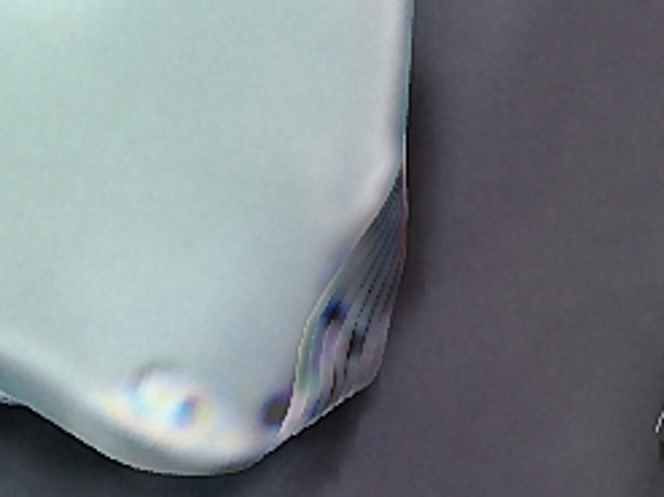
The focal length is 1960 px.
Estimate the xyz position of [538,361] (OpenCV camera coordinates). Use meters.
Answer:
(0.020, 0.011, 0.193)

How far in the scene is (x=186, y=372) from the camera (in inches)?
6.92

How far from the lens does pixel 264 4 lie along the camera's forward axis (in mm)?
177

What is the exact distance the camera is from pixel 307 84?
0.178 m

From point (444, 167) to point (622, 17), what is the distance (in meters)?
0.025

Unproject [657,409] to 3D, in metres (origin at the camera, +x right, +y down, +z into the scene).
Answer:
(0.031, 0.016, 0.194)

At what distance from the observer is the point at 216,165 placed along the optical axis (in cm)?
17.7

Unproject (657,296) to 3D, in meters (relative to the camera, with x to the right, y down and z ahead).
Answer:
(0.032, 0.005, 0.197)

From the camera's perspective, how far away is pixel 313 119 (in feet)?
0.586

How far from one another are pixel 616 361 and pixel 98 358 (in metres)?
0.053

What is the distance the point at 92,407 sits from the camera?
0.171 metres

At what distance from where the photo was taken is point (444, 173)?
0.639 feet

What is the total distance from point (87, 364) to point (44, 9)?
0.032 m

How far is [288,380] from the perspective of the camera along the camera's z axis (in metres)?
0.178

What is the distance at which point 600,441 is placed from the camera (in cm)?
19.3
